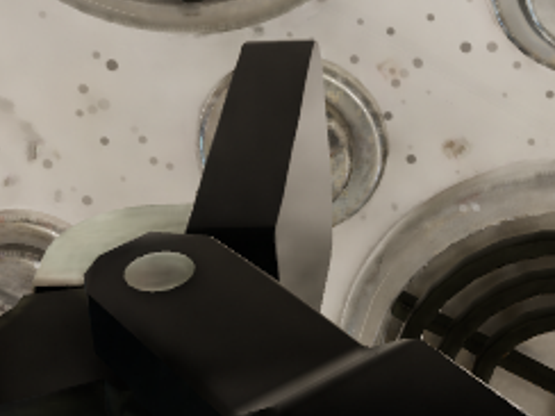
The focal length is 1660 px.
what depth is the spot at column 26, row 310 at
about 122 mm
As seen in the photo, which lies farther from the camera: the spot at column 35, row 323 or the spot at column 194, row 32?
the spot at column 194, row 32
What's the distance from my viewpoint to the spot at column 453, row 301?
about 477 mm
How much distance separates the camera from the spot at column 249, row 314?
about 110 mm
What's the distance to the spot at column 415, row 292 from the camera position?
about 477 mm
Give an estimate of the distance between the spot at column 35, row 323 and the spot at column 415, row 292.
about 362 mm
Distance from camera to the spot at column 292, row 73: does it exceed 300 mm?
no
